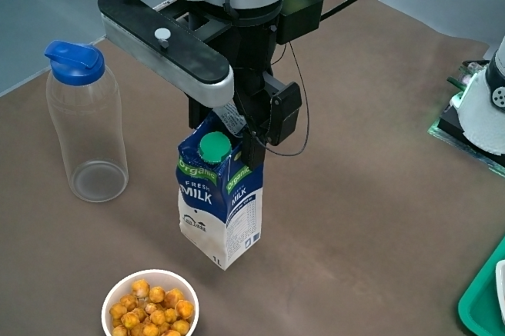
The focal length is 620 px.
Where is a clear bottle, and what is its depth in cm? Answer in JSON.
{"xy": [96, 125], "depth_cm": 78.7}
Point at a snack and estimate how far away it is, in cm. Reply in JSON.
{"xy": [175, 294], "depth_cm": 77.3}
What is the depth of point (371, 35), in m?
1.256
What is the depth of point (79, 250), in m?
0.864
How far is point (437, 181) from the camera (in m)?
1.035
